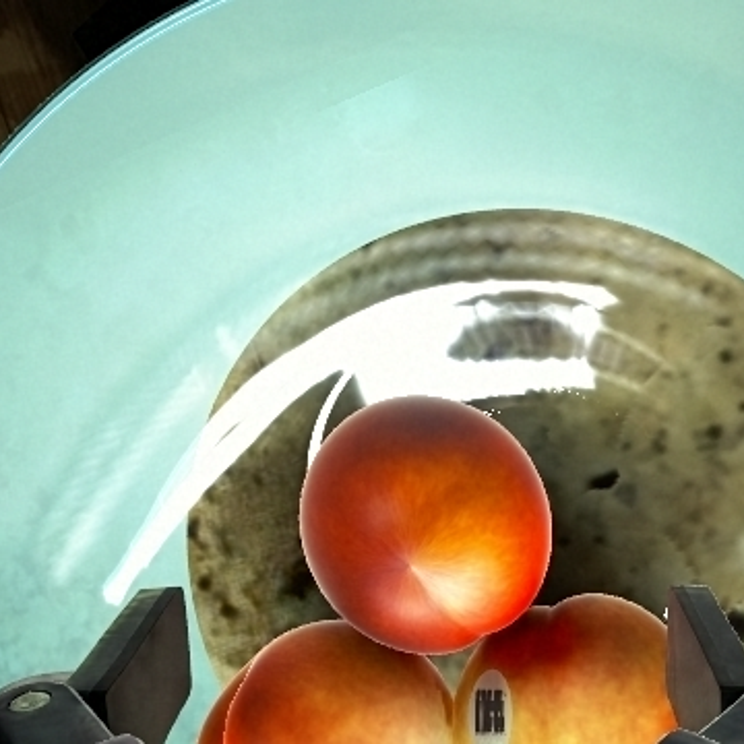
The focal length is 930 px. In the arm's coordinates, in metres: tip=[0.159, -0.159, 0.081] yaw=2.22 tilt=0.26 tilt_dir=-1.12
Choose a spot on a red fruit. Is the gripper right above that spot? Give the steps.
Red fruit: pixel (397, 490)
Where the gripper would land: (477, 544)
Gap right in the image ≈ -0.020 m
Gap up in the image ≈ 0.012 m
Image right, in the arm's axes = (cos(yaw), sin(yaw)) = (cos(2.22), sin(2.22)) = (-0.605, 0.797)
Image up, in the arm's axes = (-sin(yaw), cos(yaw)) = (-0.797, -0.605)
Move = gap right · image right + gap up · image up = -0.020 · (-0.605, 0.797) + 0.012 · (-0.797, -0.605) = (0.003, -0.023) m
New position = tip + move = (0.159, -0.159) + (0.003, -0.023) = (0.162, -0.182) m
Length of the move = √(0.003² + (-0.023)²) = 0.023 m
Lined up (within 0.02 m)? 0.023 ≥ 0.02, so no
